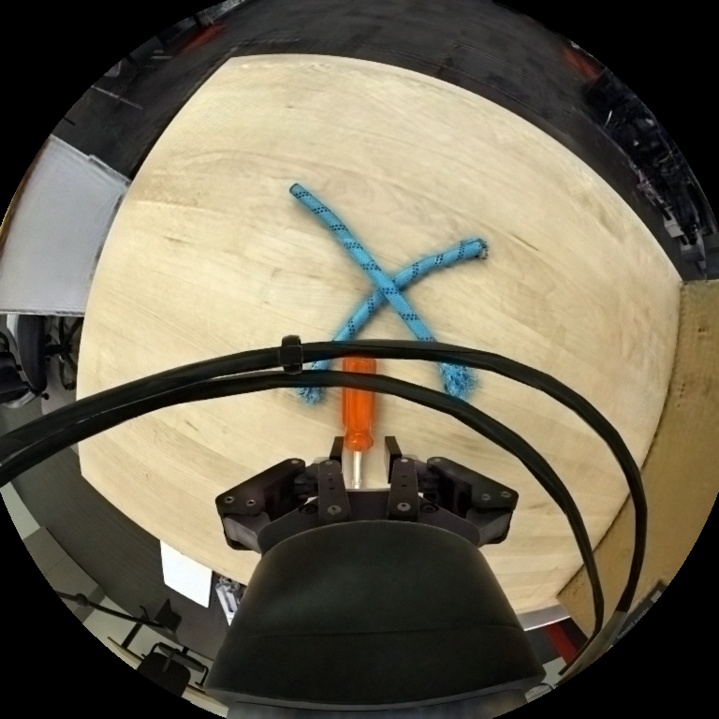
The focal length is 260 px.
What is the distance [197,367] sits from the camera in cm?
5.0

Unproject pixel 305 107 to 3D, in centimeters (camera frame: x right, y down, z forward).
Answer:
(-6.8, -32.1, 22.1)

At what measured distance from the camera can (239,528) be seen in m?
0.086

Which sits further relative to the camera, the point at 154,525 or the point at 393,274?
the point at 154,525

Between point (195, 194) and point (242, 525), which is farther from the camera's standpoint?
point (195, 194)

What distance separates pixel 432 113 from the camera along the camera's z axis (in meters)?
0.224

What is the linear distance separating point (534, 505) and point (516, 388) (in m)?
0.182

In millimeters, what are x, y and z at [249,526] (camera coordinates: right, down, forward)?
(-44, 67, 85)

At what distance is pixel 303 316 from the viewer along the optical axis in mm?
245

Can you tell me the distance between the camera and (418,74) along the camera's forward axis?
8.47 inches

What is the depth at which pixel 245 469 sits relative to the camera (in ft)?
0.845

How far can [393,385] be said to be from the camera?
2.51 inches

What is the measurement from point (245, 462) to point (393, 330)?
212mm

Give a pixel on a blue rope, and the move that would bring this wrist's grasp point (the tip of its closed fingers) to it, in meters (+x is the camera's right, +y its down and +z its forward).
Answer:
[437, 259], offset (0.070, -0.160, 0.042)

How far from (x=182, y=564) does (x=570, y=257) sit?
3.213ft

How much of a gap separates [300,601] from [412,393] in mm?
51

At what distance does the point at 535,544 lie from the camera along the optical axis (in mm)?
276

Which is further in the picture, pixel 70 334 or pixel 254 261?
pixel 70 334
